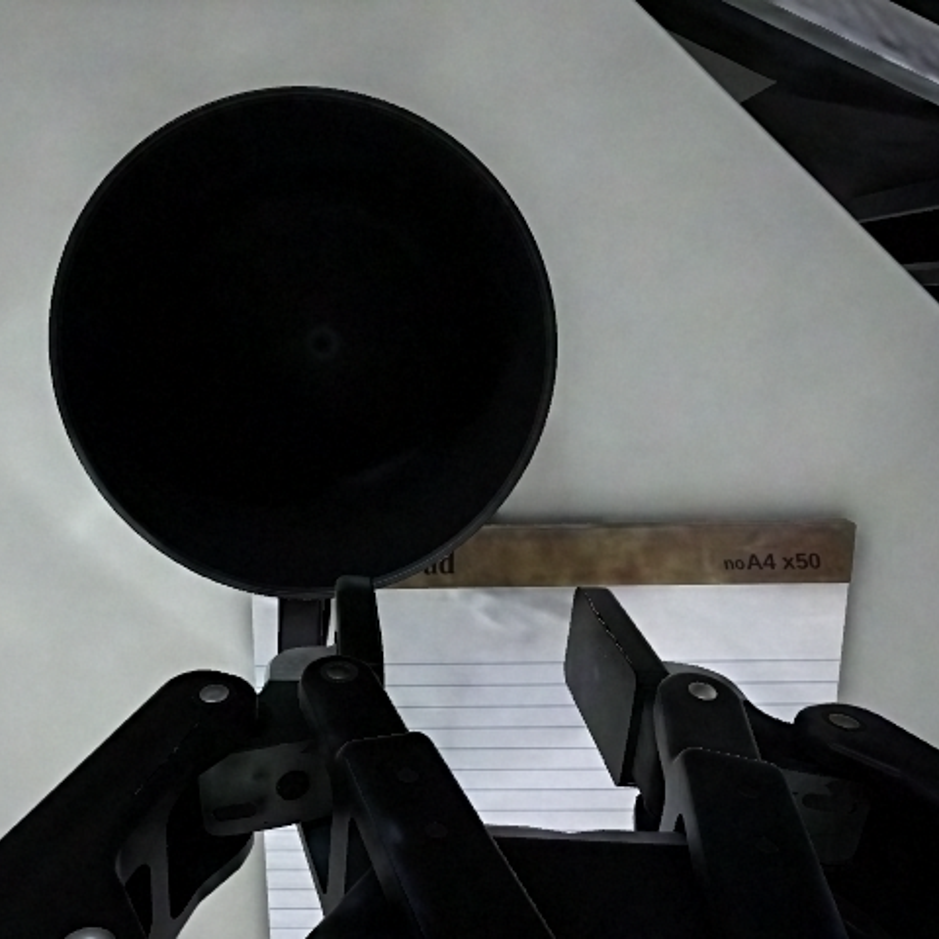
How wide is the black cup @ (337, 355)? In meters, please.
The black cup @ (337, 355): about 0.130 m.
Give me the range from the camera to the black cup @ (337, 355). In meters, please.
The camera is 0.286 m from the black cup @ (337, 355).
